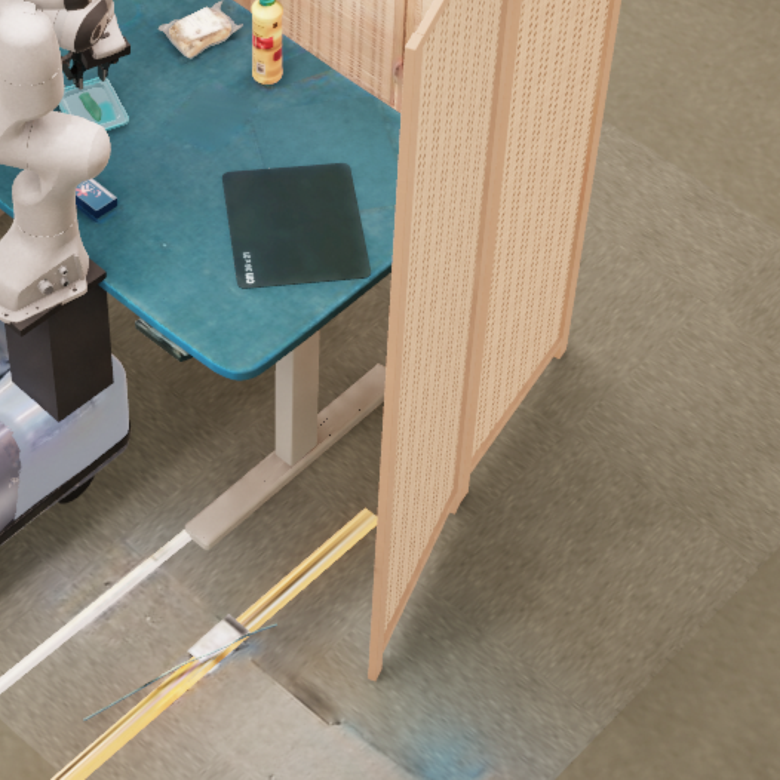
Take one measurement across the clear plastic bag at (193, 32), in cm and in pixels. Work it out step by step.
Real span ≈ 12.9 cm
Edge pixels: (172, 44), (226, 15)
Span in the image = √((226 - 172)² + (44 - 15)²) = 61 px
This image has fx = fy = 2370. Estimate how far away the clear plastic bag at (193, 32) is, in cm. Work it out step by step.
Distance from the camera = focal length · real span / span in the image = 2370 · 12.9 / 61 = 501.2 cm
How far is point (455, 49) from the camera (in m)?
3.701
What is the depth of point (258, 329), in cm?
430.0
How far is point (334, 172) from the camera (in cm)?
456.9
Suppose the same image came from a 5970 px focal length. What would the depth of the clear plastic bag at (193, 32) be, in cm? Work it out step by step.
Distance from the camera = focal length · real span / span in the image = 5970 · 12.9 / 61 = 1262.5 cm
